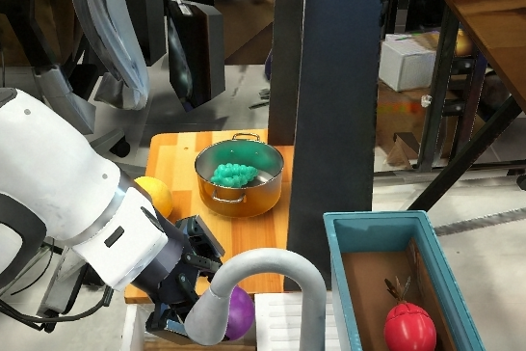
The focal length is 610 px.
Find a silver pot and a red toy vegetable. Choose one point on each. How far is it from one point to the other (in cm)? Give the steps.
Silver pot: at (231, 205), depth ≈ 85.6 cm
Red toy vegetable: at (402, 337), depth ≈ 49.6 cm
Difference in the image plane ≈ 16.3 cm
Depth difference = 85.6 − 49.6 = 36.0 cm
Straight-line distance = √(difference in the image plane² + depth difference²) = √(16.3² + 36.0²) = 39.5 cm
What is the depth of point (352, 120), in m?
0.61
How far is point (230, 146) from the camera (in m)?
0.94
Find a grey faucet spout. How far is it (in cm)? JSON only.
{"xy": [215, 299], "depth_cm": 51.7}
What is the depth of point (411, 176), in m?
1.77
